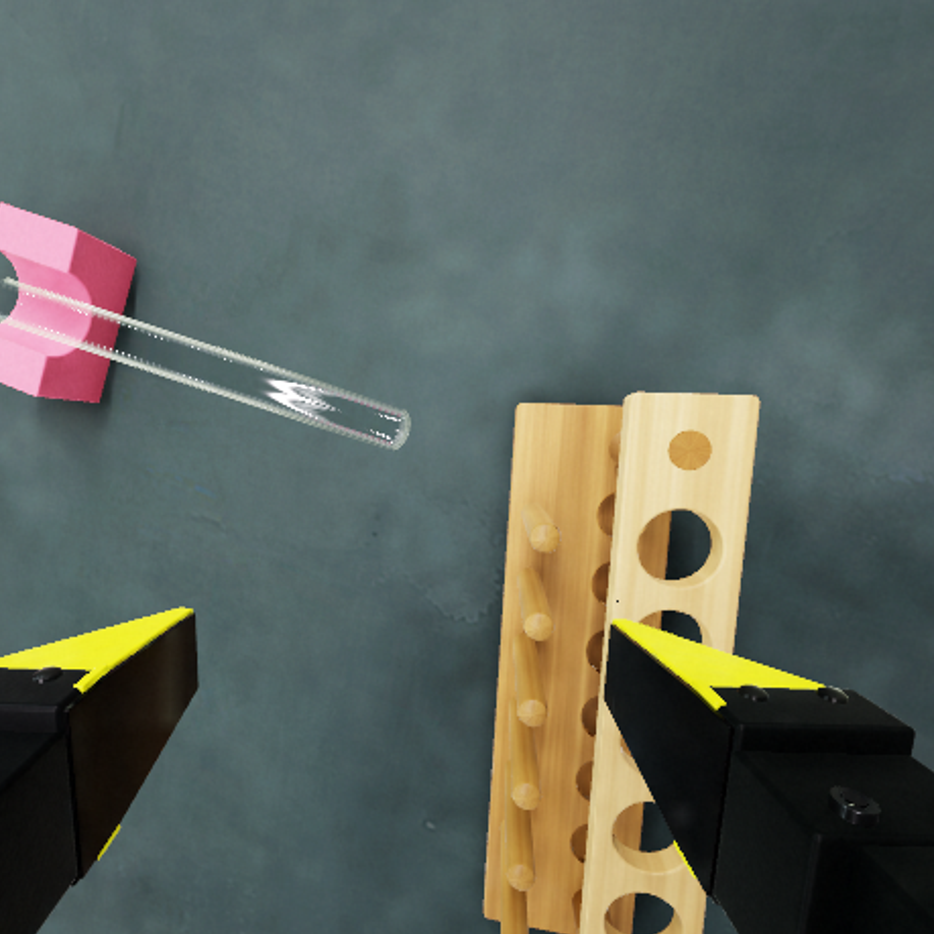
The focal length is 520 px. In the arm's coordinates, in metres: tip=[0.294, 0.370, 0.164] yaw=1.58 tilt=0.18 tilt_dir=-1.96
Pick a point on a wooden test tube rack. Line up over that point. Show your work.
Wooden test tube rack: pixel (627, 458)
Spot straight below the gripper: (455, 543)
Gap right in the picture ≈ 0.055 m
Gap up in the picture ≈ 0.043 m
Picture right, in the arm's axes = (cos(yaw), sin(yaw)) = (cos(1.58), sin(1.58)) = (-0.009, 1.000)
Picture up, in the arm's axes = (-sin(yaw), cos(yaw)) = (-1.000, -0.009)
Move = gap right × picture right + gap up × picture up = 0.055 × (-0.009, 1.000) + 0.043 × (-1.000, -0.009) = (-0.043, 0.055) m
Target = tip + move = (0.294, 0.370) + (-0.043, 0.055) = (0.251, 0.425) m
Distance to move = √((-0.043)² + 0.055²) = 0.070 m
Lined up already (within 0.02 m)? 0.070 ≥ 0.02, so no
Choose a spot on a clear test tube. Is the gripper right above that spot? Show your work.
Clear test tube: pixel (110, 328)
Spot straight below the gripper: (455, 543)
Gap right in the picture ≈ -0.155 m
Gap up in the picture ≈ 0.095 m
Picture right, in the arm's axes = (cos(yaw), sin(yaw)) = (cos(1.58), sin(1.58)) = (-0.009, 1.000)
Picture up, in the arm's axes = (-sin(yaw), cos(yaw)) = (-1.000, -0.009)
Move = gap right × picture right + gap up × picture up = -0.155 × (-0.009, 1.000) + 0.095 × (-1.000, -0.009) = (-0.094, -0.156) m
Target = tip + move = (0.294, 0.370) + (-0.094, -0.156) = (0.200, 0.214) m
Distance to move = √((-0.094)² + (-0.156)²) = 0.182 m
Lined up (within 0.02 m)? 0.182 ≥ 0.02, so no
